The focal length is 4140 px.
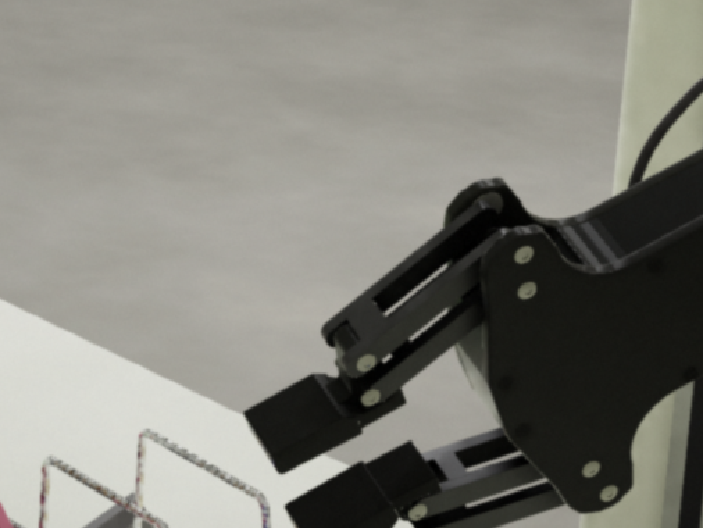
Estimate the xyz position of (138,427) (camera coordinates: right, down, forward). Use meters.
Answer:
(-0.075, 0.057, 1.445)

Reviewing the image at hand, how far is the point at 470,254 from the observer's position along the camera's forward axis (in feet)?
2.965

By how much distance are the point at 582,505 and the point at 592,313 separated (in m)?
0.056

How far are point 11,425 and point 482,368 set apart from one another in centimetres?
53.9

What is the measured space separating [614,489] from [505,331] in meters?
0.063

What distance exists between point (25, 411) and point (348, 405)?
548 millimetres

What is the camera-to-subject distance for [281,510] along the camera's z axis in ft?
4.551

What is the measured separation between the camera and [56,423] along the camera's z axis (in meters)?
1.444

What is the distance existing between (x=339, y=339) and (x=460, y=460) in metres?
0.057

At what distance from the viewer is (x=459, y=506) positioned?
94.3 cm

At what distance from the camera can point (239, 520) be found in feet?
4.518

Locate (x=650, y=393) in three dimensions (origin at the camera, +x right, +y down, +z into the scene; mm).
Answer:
(68, 30, 942)

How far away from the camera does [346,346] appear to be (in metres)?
0.908

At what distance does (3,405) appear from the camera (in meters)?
1.455

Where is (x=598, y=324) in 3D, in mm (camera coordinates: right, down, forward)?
(55, 13, 922)

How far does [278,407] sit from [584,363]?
70 millimetres

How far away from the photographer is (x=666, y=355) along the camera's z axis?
36.87 inches

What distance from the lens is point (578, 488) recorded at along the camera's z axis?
95.0 centimetres
